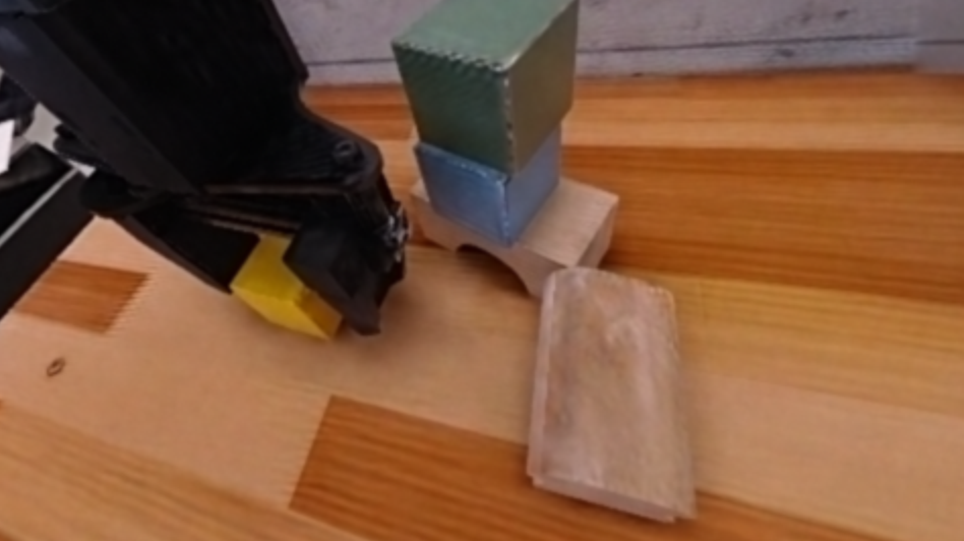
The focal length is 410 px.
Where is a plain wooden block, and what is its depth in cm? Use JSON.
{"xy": [600, 436], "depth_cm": 8.4}
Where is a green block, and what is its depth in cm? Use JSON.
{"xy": [511, 53], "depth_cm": 7.6}
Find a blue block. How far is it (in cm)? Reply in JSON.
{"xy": [511, 202], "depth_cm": 10.4}
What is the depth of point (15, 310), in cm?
19.0
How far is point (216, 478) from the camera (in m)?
0.125
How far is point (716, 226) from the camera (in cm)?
14.1
